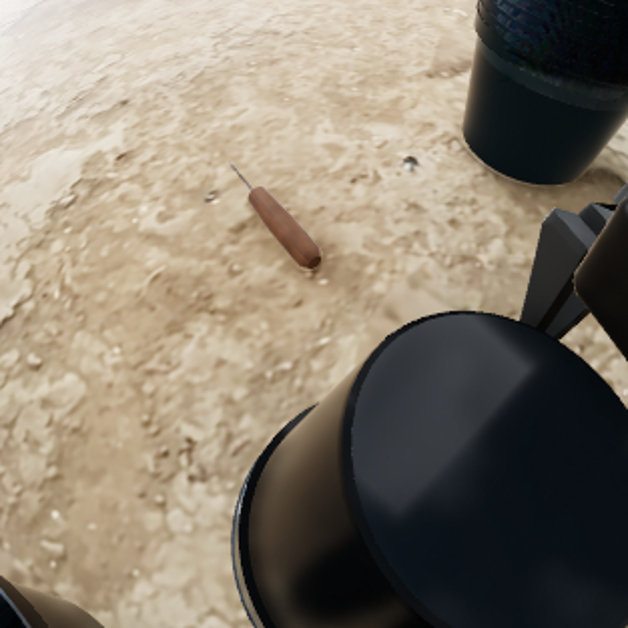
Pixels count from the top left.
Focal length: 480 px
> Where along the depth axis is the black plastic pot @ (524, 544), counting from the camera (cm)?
10.1 cm.
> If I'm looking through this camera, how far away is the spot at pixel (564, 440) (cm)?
12.5 cm.
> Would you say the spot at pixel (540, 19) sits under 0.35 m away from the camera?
Yes.
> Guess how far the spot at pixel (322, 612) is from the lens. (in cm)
11.5 cm.
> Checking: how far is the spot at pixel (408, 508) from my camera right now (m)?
0.102 m.
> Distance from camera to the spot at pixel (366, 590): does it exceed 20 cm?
No.
